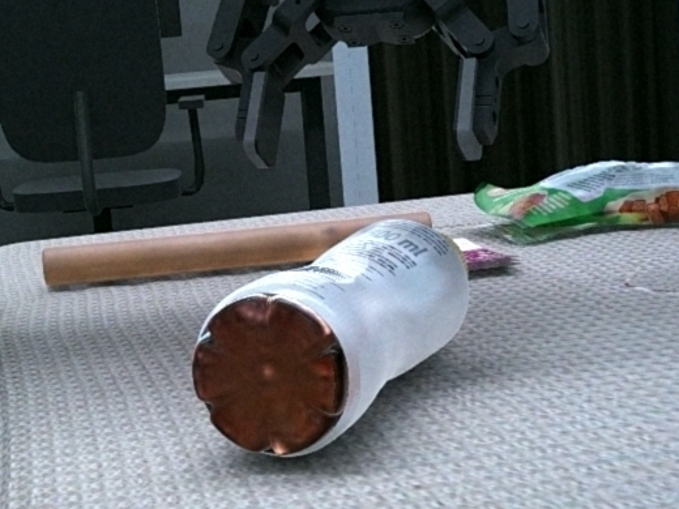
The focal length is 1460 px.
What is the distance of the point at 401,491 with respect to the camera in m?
0.462

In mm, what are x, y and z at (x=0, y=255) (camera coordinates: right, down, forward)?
(-248, 1, 1054)

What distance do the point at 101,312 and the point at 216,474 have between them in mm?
323

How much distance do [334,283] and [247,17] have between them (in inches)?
7.61

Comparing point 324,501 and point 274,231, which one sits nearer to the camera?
point 324,501

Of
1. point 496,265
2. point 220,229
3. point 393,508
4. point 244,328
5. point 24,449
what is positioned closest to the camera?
point 393,508

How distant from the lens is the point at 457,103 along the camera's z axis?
0.595 meters

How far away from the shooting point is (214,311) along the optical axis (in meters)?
0.496

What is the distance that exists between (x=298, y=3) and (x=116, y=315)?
0.768 feet

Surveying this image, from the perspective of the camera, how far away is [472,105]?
59.3cm

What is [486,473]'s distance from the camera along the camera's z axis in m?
0.474

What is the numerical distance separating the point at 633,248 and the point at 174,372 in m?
0.343

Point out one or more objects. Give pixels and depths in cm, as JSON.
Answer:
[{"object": "white bottle", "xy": [276, 383], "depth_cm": 48.8}, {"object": "brown wooden rolling pin", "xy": [298, 248], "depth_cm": 89.5}]

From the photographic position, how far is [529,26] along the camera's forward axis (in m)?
0.597

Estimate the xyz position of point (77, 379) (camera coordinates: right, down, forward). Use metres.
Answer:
(-0.117, 0.056, 0.646)

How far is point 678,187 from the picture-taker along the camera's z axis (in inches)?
36.76

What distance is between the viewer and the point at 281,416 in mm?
487

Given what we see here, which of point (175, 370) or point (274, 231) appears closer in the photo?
point (175, 370)
